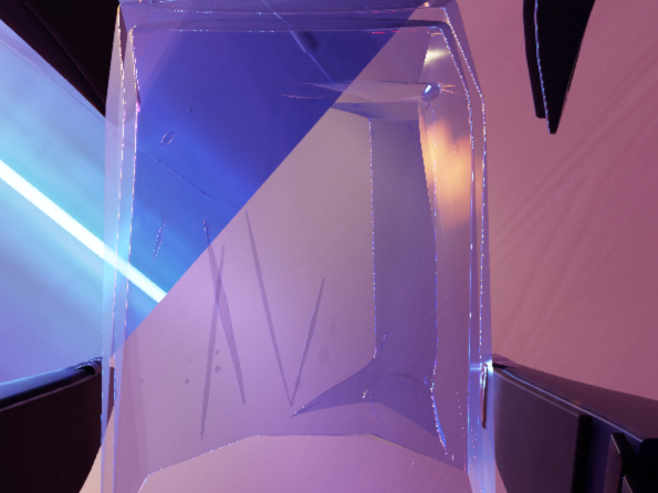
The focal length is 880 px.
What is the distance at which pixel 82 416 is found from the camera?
168 mm

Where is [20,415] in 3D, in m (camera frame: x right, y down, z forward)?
(-0.050, 0.027, 0.145)

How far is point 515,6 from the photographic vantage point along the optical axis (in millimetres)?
592

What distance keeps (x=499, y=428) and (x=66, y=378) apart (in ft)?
0.269

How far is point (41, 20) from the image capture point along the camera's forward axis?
0.165m

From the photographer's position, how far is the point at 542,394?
0.146 metres

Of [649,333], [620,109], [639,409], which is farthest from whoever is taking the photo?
[620,109]

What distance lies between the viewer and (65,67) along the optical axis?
0.175 meters

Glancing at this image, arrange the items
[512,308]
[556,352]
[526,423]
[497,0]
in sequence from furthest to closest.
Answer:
[497,0], [512,308], [556,352], [526,423]

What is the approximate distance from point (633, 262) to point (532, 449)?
0.210 metres

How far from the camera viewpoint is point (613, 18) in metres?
0.482

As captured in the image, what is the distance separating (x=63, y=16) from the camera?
168mm

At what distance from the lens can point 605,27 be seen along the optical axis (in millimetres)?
482

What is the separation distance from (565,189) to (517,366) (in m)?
0.249

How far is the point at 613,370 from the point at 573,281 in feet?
0.185

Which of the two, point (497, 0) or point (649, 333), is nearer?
point (649, 333)

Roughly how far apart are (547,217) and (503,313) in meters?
0.054

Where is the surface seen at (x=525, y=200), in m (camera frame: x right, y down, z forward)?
(0.096, -0.022, 0.426)

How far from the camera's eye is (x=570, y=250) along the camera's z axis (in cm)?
37.5

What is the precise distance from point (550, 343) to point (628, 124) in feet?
0.403

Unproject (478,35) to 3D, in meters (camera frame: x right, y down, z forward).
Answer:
(0.103, -0.146, 0.605)

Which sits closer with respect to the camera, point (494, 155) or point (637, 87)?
point (637, 87)

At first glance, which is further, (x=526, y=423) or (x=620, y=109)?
(x=620, y=109)
